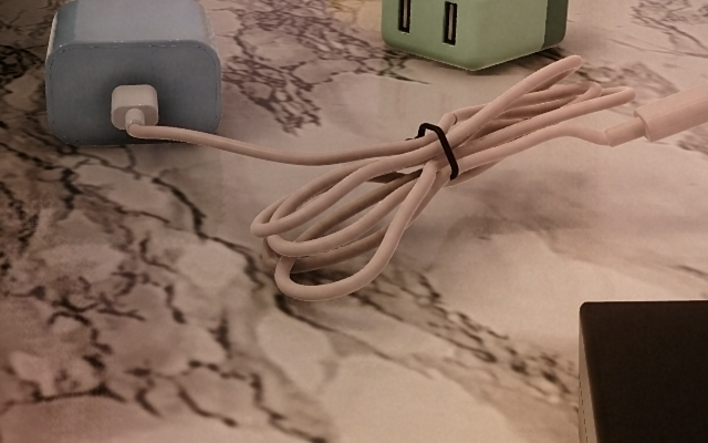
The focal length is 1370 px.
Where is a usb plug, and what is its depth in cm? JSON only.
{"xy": [131, 102], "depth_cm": 32.2}
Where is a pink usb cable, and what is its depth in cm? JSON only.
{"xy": [209, 141], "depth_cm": 29.8}
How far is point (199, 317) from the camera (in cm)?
25.9
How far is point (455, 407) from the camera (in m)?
0.231
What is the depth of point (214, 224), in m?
0.300
